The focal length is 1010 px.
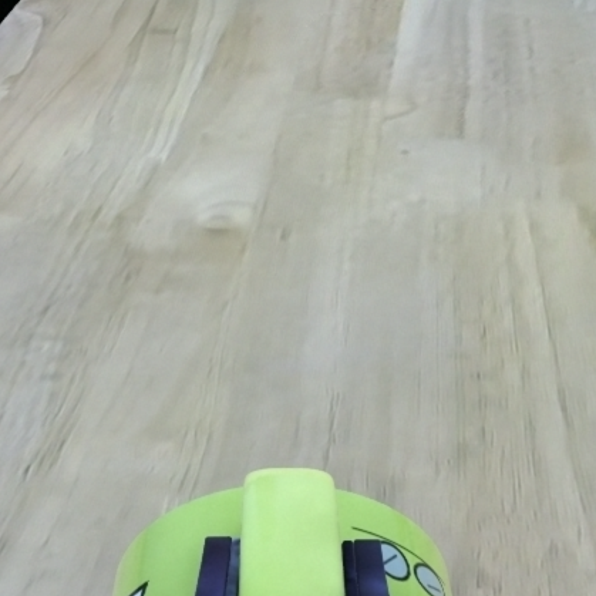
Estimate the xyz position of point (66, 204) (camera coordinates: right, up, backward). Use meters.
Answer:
(-0.106, 0.043, -0.467)

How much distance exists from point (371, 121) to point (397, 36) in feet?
0.33

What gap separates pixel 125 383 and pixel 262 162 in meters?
0.16

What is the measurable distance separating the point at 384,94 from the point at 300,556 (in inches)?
16.04

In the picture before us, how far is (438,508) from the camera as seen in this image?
324 mm

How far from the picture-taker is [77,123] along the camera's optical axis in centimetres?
52.5

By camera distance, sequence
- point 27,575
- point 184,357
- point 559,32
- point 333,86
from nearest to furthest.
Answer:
point 27,575 < point 184,357 < point 333,86 < point 559,32

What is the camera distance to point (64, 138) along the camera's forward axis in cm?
51.3

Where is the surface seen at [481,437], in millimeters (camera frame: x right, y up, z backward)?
(63, -48, -348)

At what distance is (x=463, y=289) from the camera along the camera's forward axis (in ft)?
1.35

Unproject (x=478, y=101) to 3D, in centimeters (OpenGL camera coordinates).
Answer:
(9.4, 10.1, -53.2)

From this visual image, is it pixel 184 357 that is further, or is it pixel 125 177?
pixel 125 177

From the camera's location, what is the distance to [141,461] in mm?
343

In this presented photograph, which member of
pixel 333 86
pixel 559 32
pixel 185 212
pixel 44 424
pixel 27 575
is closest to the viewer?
pixel 27 575

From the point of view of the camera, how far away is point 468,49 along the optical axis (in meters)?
0.58

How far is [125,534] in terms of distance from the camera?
319 millimetres

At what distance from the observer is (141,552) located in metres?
0.23

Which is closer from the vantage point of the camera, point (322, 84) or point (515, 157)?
point (515, 157)

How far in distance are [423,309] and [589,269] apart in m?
0.07

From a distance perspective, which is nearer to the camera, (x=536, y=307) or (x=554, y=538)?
(x=554, y=538)

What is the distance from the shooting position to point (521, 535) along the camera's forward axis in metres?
0.32

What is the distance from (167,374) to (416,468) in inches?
3.96

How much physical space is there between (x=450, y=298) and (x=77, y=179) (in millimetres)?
190
